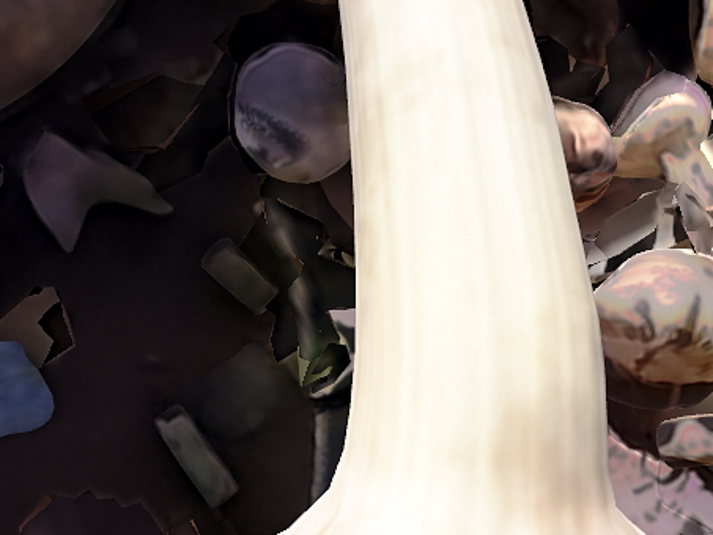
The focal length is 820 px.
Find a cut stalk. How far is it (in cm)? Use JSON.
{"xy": [178, 433], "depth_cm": 33.8}
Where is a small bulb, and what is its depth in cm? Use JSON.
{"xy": [310, 120], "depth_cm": 33.0}
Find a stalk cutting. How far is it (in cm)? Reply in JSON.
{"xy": [249, 293], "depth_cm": 34.8}
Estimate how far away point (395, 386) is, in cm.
7.2
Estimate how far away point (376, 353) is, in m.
0.07
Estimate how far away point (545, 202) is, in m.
0.08
